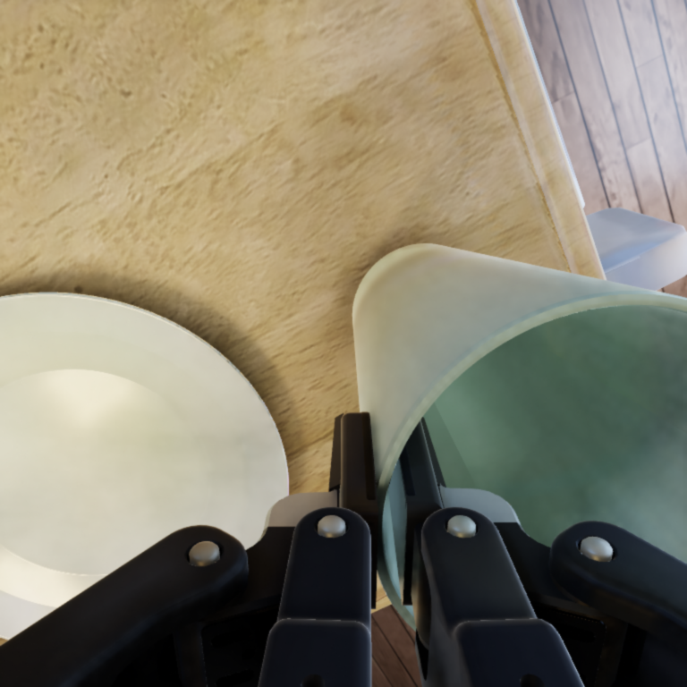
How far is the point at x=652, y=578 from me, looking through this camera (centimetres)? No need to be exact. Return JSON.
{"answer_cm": 8}
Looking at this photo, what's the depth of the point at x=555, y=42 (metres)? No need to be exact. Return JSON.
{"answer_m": 1.02}
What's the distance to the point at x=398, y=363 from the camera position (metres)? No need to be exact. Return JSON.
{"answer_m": 0.12}
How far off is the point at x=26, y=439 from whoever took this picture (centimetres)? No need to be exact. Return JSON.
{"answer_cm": 24}
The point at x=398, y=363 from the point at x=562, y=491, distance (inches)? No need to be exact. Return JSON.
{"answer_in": 3}
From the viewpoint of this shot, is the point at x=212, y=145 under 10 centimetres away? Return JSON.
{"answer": false}
